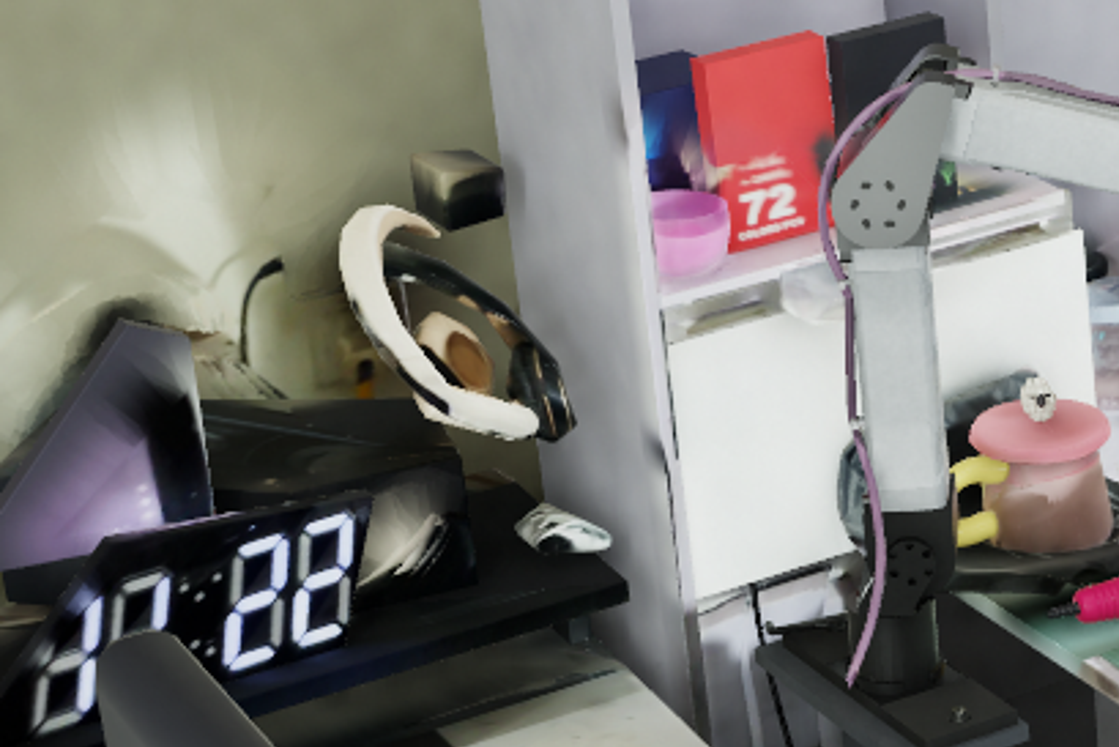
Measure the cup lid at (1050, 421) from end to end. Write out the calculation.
True span ≈ 10.6 cm
Edge pixels: (973, 421), (1110, 421)
Apparent span = 1110 − 973 = 137 px
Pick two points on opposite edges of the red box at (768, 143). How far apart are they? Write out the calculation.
True span ≈ 15.3 cm
Edge pixels: (756, 44), (781, 237)
Apparent span = √((781 − 756)² + (237 − 44)²) = 195 px
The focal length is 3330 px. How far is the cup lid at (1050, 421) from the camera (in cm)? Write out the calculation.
Depth = focal length × true span / apparent span = 3330 × 10.6 / 137 = 257.6 cm
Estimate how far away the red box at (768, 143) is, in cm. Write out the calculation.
Depth = focal length × true span / apparent span = 3330 × 15.3 / 195 = 261.3 cm
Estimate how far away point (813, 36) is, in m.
2.553
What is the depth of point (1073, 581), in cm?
250.0
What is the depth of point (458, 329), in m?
2.556
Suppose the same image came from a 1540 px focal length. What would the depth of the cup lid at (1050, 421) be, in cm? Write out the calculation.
Depth = focal length × true span / apparent span = 1540 × 10.6 / 137 = 119.2 cm
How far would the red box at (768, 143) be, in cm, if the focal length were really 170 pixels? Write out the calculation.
Depth = focal length × true span / apparent span = 170 × 15.3 / 195 = 13.3 cm
